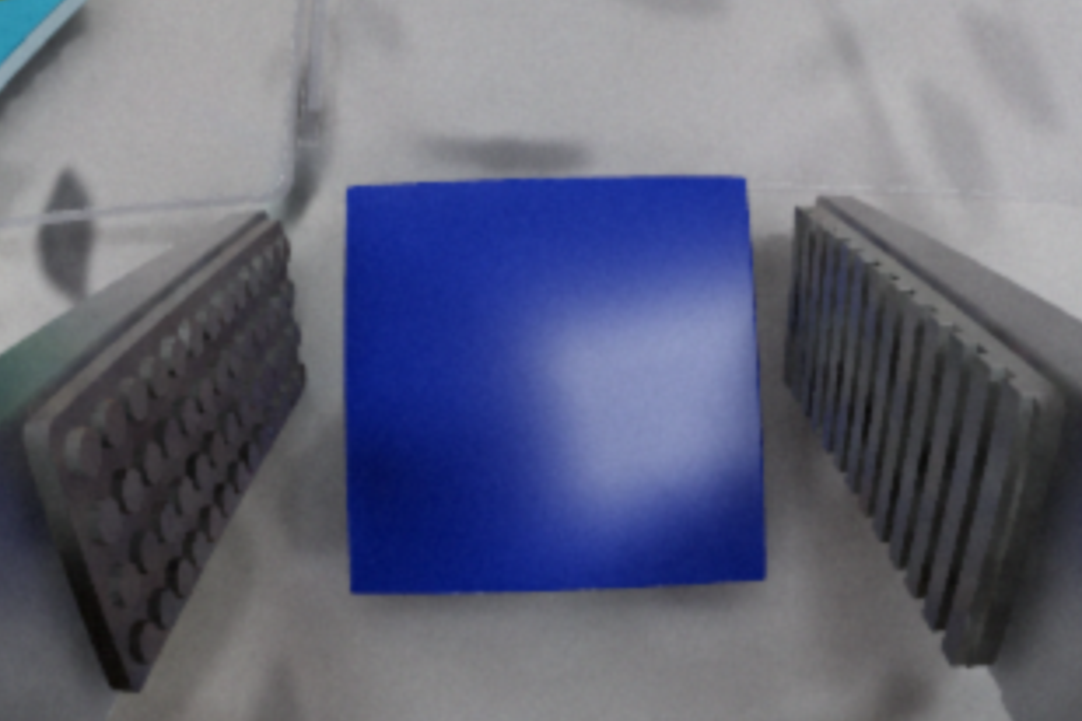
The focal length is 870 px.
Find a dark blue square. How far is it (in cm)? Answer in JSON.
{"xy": [562, 309], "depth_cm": 10.1}
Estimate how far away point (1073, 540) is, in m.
0.046
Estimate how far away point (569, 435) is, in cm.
10.0
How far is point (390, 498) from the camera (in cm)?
9.9
